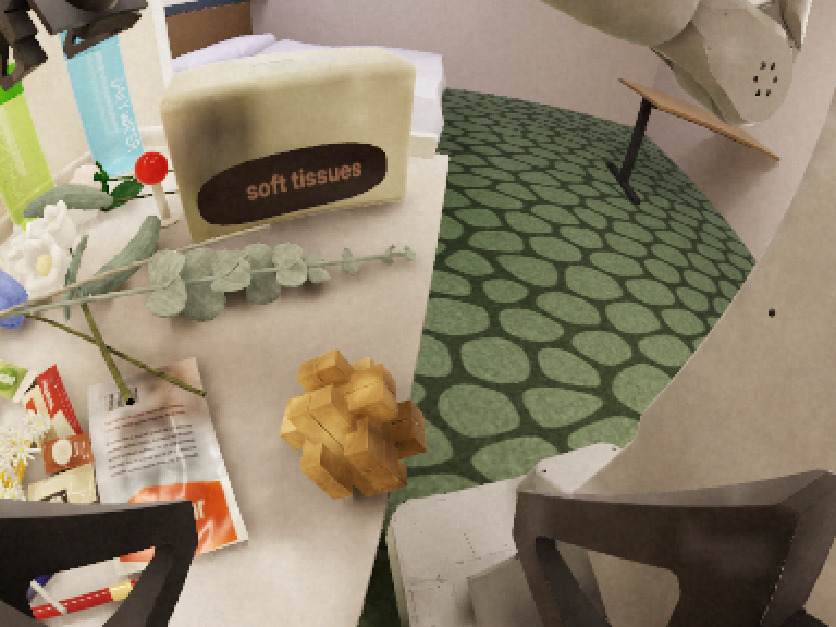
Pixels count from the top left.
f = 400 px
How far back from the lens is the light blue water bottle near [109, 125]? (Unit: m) 0.364 m
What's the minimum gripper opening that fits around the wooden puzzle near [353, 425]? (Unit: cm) 4.8 cm
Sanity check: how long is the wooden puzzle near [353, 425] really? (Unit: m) 0.067 m
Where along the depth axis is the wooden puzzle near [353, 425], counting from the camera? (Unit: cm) 14.2 cm
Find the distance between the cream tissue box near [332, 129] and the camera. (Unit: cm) 27.6 cm
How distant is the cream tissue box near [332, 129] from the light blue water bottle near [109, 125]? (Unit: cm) 29.5 cm
